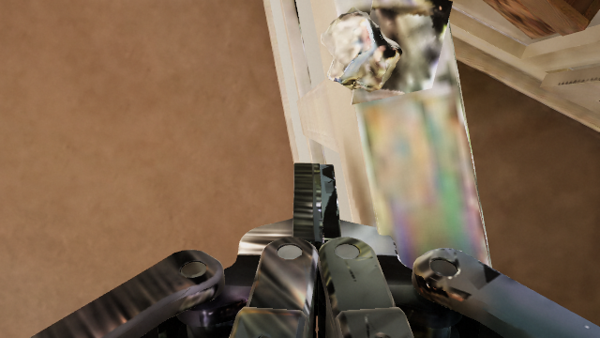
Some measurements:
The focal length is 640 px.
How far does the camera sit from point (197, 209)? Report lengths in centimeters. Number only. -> 112
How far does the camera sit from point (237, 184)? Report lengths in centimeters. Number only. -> 112
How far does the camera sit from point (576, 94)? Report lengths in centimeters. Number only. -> 97
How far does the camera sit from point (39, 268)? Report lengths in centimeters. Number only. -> 112
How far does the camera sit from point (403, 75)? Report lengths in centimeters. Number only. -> 14
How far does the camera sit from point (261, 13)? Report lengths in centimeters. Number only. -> 110
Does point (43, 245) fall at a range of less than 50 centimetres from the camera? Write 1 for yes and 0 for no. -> 0
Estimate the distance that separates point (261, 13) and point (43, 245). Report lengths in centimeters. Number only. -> 55
